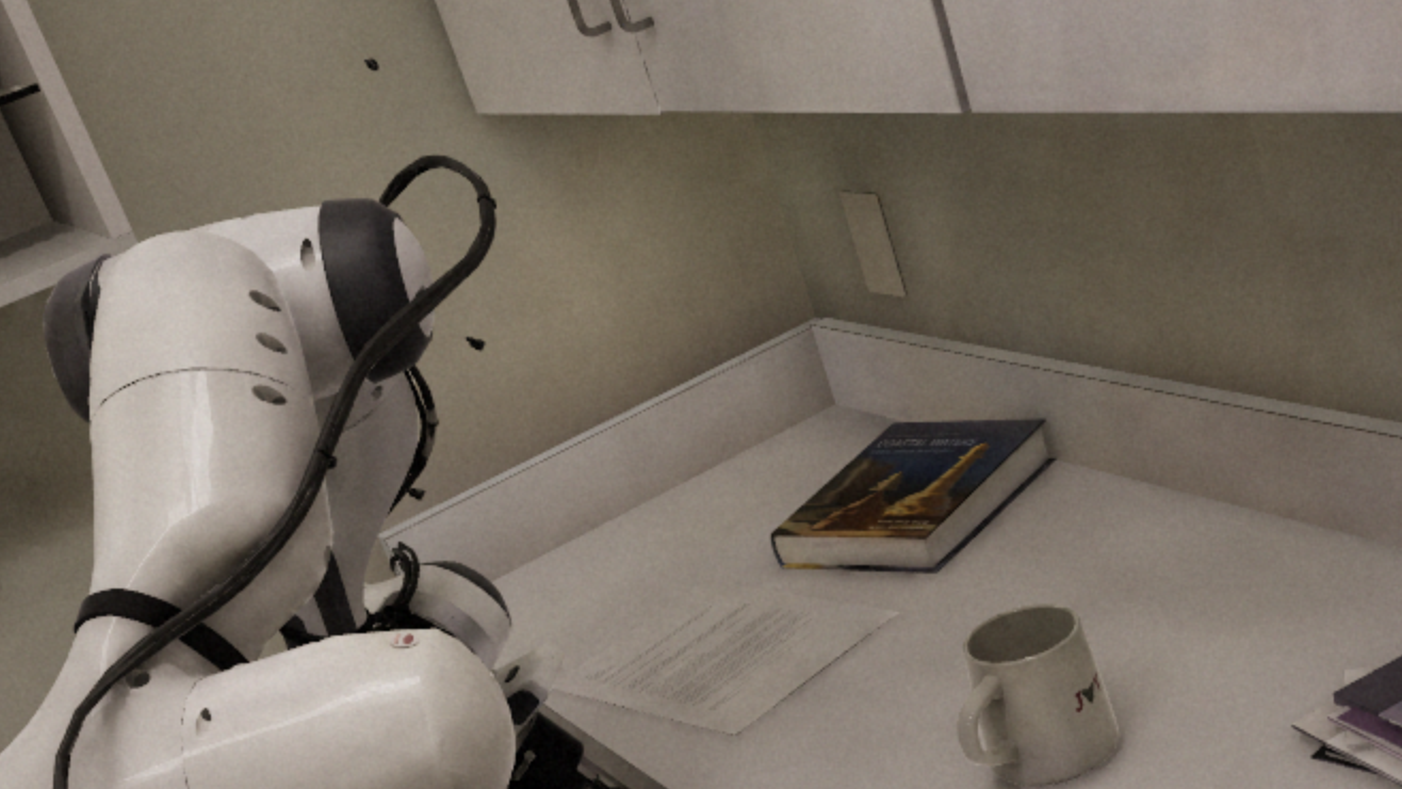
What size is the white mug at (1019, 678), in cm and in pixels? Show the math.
Actual span ≈ 13.6 cm
Edges: (998, 614), (1054, 783)
Apparent span = √((1054 - 998)² + (783 - 614)²) = 178 px
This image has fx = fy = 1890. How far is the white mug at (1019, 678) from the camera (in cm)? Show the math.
Depth = focal length · actual span / apparent span = 1890 · 13.6 / 178 = 144.4 cm
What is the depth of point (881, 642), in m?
1.690
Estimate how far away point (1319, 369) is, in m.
1.557
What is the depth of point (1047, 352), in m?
1.889
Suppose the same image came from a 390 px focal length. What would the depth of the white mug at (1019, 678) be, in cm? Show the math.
Depth = focal length · actual span / apparent span = 390 · 13.6 / 178 = 29.8 cm
